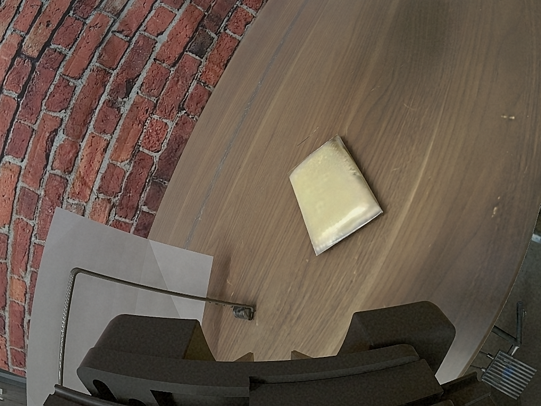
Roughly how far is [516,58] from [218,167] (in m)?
0.486

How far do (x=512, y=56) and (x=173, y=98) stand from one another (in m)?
0.711

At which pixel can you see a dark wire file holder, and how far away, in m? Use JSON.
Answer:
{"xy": [242, 308], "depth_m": 0.301}

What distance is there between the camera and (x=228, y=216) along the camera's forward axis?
1.374 feet

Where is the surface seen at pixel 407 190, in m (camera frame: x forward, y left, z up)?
(0.217, -0.121, 0.011)

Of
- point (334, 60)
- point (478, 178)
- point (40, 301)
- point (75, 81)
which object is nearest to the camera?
point (478, 178)

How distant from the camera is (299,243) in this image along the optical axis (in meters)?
0.293

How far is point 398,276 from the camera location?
199 mm

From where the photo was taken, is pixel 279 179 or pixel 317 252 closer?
pixel 317 252

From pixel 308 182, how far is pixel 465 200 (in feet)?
0.519

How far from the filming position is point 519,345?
14.46 inches

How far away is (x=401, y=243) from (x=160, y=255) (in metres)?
0.275

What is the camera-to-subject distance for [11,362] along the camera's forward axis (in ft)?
1.619

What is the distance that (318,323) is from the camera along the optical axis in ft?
0.786

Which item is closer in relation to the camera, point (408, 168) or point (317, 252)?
point (408, 168)

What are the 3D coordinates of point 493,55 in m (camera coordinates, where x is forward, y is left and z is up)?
(0.171, -0.219, 0.144)

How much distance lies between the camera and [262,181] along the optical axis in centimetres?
38.1

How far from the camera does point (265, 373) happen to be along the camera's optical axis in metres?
0.034
